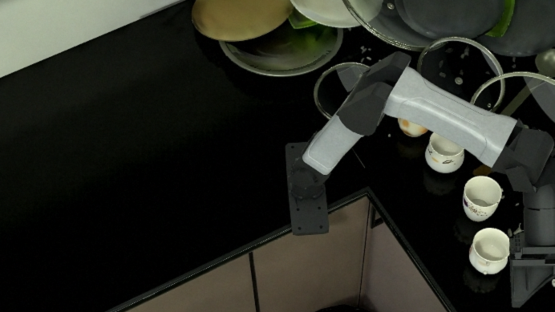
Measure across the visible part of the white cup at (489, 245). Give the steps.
Real size ≈ 8.2 cm
Edge pixels: (489, 227), (489, 274)
Size in pixels = 274 - 227 = 47 px
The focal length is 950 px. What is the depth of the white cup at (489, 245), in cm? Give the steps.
Depth = focal length × real size / size in pixels = 950 × 8.2 / 47 = 165.7 cm
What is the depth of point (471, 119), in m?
1.369
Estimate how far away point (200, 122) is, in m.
1.910
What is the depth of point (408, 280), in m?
1.996
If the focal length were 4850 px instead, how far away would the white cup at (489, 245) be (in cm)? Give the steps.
Depth = focal length × real size / size in pixels = 4850 × 8.2 / 47 = 846.2 cm
